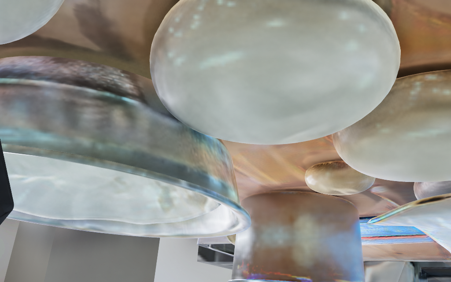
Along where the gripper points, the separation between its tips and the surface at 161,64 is 9 centimeters.
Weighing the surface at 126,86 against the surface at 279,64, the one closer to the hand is the surface at 279,64.
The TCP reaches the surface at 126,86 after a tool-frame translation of 5 centimeters to the left, 2 centimeters down and 11 centimeters forward.
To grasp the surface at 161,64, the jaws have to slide left.
